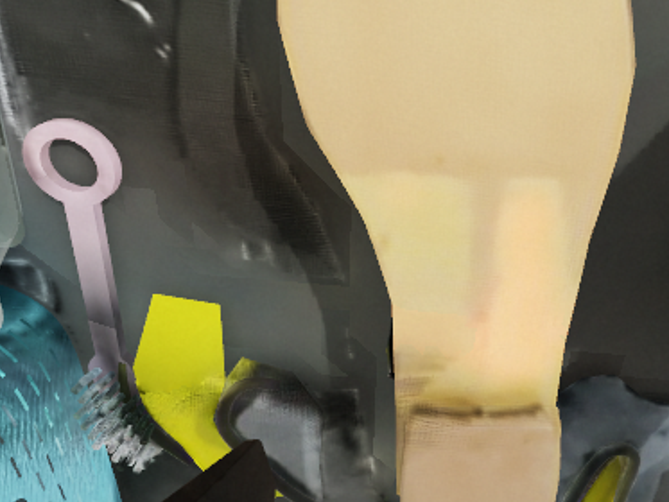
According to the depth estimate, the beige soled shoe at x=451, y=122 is 154 millimeters from the camera.
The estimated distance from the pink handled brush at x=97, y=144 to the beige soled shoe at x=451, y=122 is 129 millimeters.
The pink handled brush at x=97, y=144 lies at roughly 226 millimeters from the camera.
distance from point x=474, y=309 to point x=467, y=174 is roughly 43 millimeters
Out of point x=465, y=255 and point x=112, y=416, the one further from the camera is point x=112, y=416.
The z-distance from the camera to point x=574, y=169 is 151 millimeters.
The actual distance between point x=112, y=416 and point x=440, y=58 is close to 210 millimeters.
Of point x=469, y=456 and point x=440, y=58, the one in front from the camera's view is point x=440, y=58.
